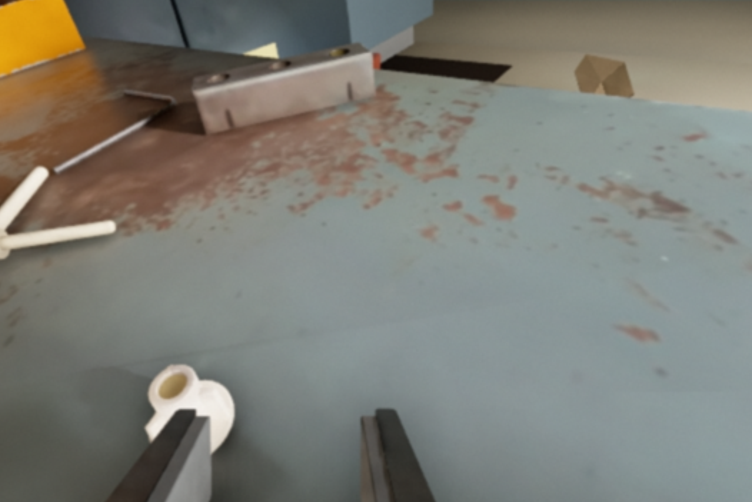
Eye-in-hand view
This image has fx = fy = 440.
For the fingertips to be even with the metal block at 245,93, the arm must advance 19.4 centimeters.
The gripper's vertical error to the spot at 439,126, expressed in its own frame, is 9.1 centimeters up.
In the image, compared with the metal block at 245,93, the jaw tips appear lower.
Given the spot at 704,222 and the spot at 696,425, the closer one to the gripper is the spot at 696,425.
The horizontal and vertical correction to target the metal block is 4.3 centimeters left and 11.6 centimeters up.
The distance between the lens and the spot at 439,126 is 25.5 centimeters.
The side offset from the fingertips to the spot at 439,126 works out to 7.5 centimeters right.
